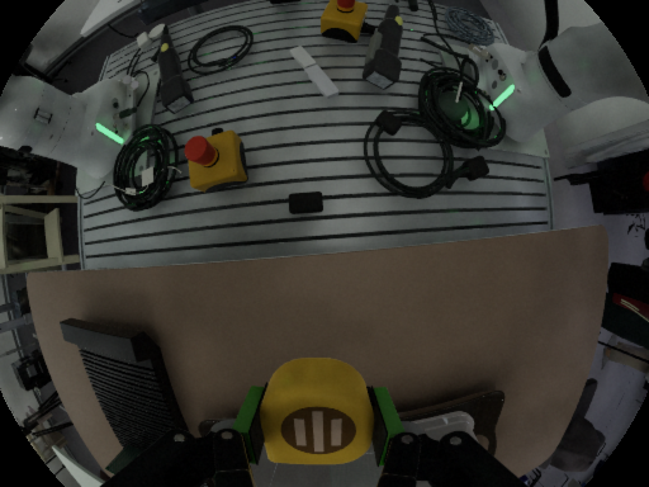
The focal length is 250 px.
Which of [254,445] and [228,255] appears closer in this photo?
[254,445]

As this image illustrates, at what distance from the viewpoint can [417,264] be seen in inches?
9.36

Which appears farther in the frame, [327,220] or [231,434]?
[327,220]

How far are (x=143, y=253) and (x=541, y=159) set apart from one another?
84.2 cm

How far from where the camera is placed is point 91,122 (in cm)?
23.7

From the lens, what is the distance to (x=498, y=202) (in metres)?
0.370

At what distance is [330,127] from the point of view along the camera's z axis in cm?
36.2

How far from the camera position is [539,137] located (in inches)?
13.93

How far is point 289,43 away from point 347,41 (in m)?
0.110

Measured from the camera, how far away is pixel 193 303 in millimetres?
238

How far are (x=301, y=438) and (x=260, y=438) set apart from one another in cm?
1.9

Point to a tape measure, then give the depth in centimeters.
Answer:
[317,419], 9.0 centimeters

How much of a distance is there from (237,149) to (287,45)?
0.247 meters

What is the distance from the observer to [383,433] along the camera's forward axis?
0.079 metres

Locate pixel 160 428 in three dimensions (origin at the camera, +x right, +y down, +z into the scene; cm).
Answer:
(-22.9, 25.7, 21.8)

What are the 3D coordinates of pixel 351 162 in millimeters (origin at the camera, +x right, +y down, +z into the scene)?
(42, -125, 365)

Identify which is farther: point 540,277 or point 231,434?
point 540,277

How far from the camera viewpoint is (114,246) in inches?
14.42

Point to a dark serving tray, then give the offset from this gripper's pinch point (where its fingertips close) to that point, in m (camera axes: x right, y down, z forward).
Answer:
(483,425), offset (0.229, 0.172, 0.112)

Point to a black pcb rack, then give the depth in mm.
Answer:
[146, 388], 217 mm
